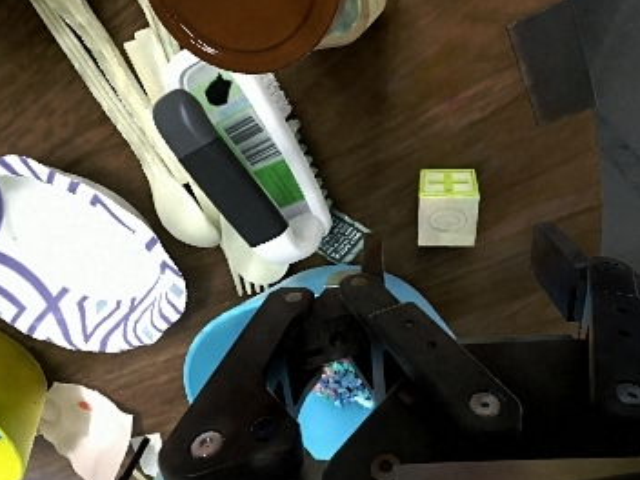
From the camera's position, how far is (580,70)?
0.170m

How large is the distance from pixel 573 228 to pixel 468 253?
0.196ft

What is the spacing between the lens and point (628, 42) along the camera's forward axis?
0.686m

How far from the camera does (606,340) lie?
0.079 m

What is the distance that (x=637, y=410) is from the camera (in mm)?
64

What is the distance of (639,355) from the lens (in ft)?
0.243

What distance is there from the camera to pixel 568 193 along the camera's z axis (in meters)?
0.204

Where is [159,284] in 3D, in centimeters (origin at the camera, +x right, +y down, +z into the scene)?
(-10.1, 2.8, 29.7)

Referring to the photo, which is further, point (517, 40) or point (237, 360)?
point (517, 40)

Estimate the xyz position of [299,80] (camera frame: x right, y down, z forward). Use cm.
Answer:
(-0.8, -7.9, 20.9)

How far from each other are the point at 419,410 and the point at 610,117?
0.918 metres

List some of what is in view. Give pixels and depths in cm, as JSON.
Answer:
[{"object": "toy block", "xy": [442, 202], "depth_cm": 19.5}, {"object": "crumpled white paper", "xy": [79, 411], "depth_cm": 42.0}, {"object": "white patterned bowl", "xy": [0, 217], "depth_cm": 30.0}, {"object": "scrub brush", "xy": [257, 190], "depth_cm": 17.6}]

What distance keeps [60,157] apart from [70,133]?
19 mm

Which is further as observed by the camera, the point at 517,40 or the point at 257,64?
the point at 517,40

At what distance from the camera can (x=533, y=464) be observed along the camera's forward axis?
6.2cm

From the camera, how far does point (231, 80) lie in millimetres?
188

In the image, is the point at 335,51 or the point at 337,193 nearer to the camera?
the point at 335,51
